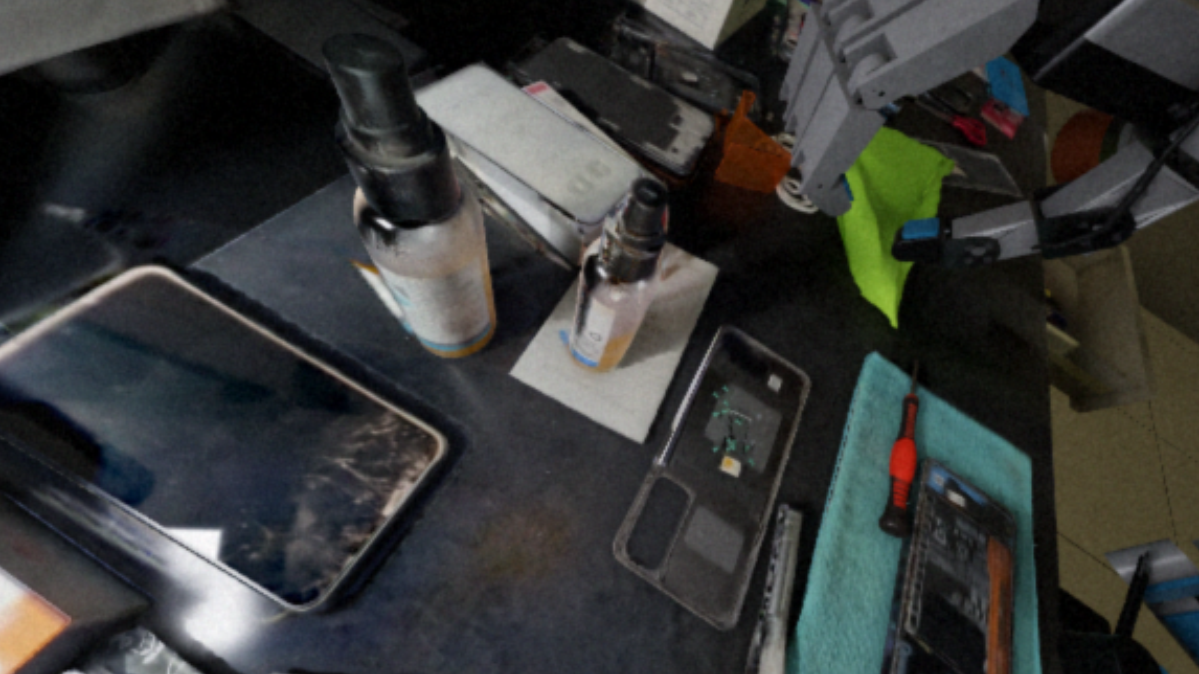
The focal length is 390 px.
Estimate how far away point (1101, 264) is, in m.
0.822
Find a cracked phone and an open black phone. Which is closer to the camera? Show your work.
Cracked phone: at (170, 369), depth ≈ 16.7 cm
Open black phone: at (969, 564), depth ≈ 23.0 cm
Comparison: 16.7 < 23.0
Closer: cracked phone
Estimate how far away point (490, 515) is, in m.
0.186
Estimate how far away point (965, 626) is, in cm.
21.3
